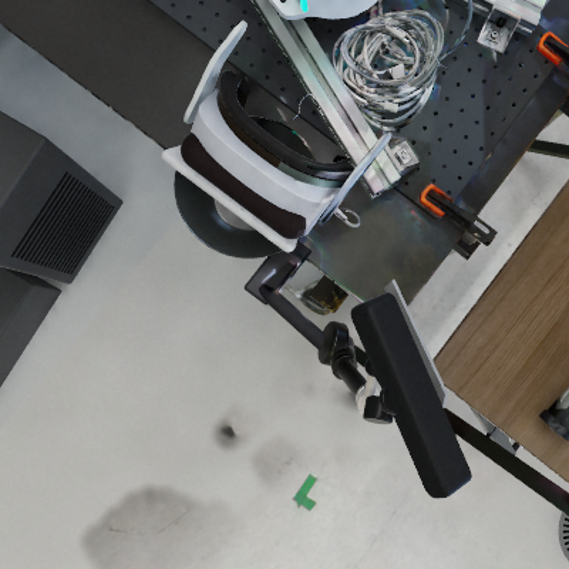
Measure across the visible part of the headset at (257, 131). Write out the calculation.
True size ≈ 20.3 cm
Edge pixels: (197, 86), (345, 197)
Apparent size = √((345 - 197)² + (197 - 86)²) = 185 px
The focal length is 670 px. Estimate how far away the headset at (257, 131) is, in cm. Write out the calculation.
Depth = focal length · true size / apparent size = 670 · 20.3 / 185 = 73.5 cm
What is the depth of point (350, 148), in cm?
82.7
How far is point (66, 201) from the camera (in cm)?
128.9
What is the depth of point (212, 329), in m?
1.607
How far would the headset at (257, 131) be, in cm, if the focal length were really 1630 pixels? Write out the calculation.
Depth = focal length · true size / apparent size = 1630 · 20.3 / 185 = 178.9 cm
